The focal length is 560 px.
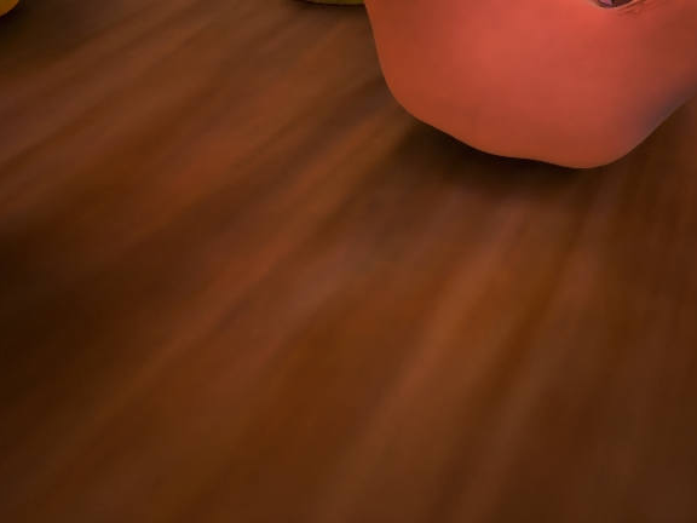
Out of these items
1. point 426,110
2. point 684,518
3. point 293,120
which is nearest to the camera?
point 684,518

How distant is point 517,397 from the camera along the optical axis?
63 millimetres

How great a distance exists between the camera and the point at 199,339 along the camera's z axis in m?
0.07

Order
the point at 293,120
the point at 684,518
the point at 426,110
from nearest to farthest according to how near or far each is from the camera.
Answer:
1. the point at 684,518
2. the point at 426,110
3. the point at 293,120

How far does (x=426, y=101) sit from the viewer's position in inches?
3.06

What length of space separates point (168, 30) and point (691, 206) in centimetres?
10.8

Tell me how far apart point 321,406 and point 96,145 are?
6.3 centimetres

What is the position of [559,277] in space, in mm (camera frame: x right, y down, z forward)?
(29, 2, 74)

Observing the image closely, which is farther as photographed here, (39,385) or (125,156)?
(125,156)

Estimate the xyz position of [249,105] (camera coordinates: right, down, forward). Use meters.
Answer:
(-0.018, -0.028, 0.103)

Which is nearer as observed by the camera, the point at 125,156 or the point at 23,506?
the point at 23,506

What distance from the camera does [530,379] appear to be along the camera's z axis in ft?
0.21

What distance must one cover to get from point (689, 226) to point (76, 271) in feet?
0.29

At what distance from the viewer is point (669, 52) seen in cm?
6.5

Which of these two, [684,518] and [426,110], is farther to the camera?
[426,110]

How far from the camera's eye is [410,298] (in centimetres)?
7.3

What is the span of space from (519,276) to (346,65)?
2.38 inches

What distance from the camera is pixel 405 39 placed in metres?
0.07

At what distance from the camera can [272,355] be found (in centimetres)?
6.8

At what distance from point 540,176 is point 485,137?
0.050ft

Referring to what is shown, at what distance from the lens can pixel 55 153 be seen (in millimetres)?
96

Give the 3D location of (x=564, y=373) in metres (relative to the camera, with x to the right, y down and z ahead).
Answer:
(0.026, 0.013, 0.064)
